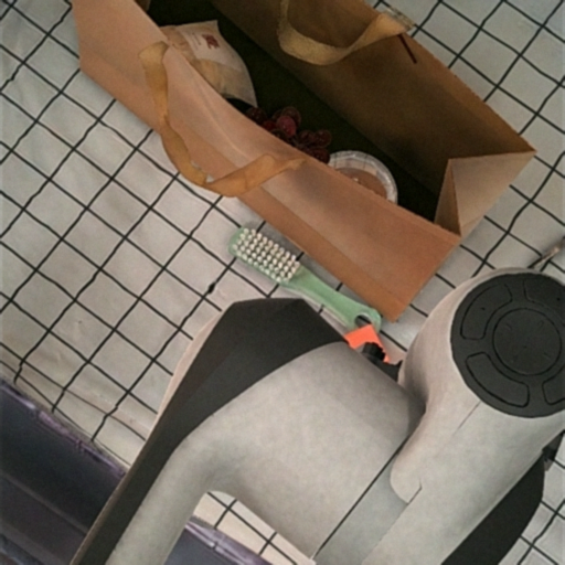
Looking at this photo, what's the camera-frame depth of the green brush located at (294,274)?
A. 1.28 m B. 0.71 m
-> A
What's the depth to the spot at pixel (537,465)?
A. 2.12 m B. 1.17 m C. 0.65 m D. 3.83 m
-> C
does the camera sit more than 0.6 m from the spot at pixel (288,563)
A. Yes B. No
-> A
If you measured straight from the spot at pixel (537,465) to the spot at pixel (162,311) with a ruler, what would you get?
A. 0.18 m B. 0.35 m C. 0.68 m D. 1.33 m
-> C
